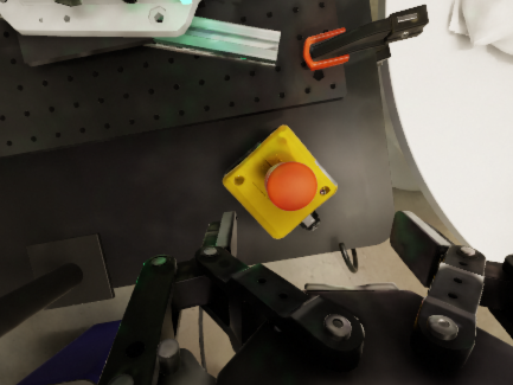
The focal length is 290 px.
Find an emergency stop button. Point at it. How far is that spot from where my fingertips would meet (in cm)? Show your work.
Where the fingertips would meet: pixel (309, 217), depth ≈ 17.1 cm
Emergency stop button: pixel (275, 193), depth ≈ 21.1 cm
Forward = object depth - fingertip depth = 21.1 - 17.1 = 4.0 cm
Right of the fingertips ≈ -1.7 cm
Down from the fingertips ≈ -1.5 cm
Distance = √(forward² + right² + down²) = √(4.0² + (-1.7)² + (-1.5)²) = 4.6 cm
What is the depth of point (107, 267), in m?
0.323
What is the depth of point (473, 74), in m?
0.374
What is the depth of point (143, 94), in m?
0.290
